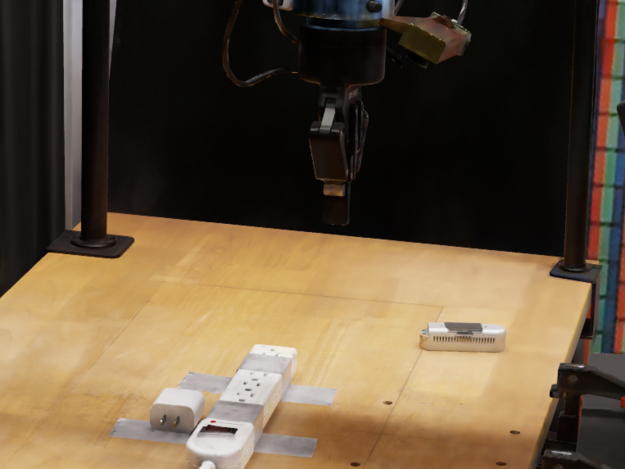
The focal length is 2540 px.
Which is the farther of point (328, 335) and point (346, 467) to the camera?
point (328, 335)

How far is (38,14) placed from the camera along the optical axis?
2.843 m

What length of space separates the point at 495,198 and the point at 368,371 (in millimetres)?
486

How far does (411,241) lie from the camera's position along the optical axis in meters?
2.954

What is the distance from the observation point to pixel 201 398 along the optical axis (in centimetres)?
234.3

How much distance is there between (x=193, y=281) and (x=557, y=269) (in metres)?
0.409

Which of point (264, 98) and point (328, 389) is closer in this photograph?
point (328, 389)

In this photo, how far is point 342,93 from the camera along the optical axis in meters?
2.159

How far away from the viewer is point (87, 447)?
7.481 feet

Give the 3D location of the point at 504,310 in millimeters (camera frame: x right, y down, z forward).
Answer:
(203, 80, 2689)

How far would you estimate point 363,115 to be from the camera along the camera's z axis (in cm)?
223.6

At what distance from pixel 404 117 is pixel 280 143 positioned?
14.7 cm

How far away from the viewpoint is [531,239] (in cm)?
292.4

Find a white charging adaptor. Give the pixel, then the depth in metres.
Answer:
(177, 402), 2.319 metres

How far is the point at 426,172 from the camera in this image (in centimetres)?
292.7

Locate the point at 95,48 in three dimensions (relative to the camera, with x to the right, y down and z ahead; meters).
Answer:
(-0.236, -0.202, 2.762)

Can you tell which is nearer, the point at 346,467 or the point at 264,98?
the point at 346,467

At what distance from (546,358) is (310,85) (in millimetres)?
531
